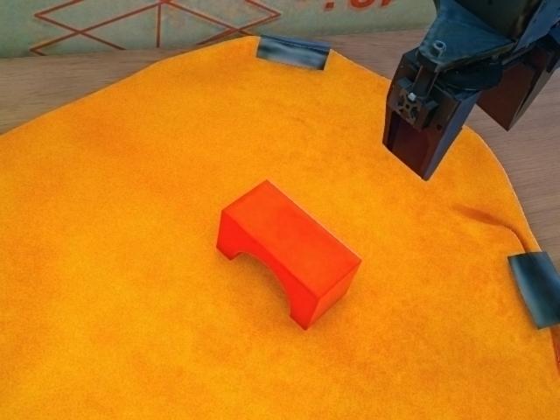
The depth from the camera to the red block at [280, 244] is 258 millimeters.
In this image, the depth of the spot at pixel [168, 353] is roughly 251 millimeters.
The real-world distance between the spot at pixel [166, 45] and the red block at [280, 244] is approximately 181 millimeters.
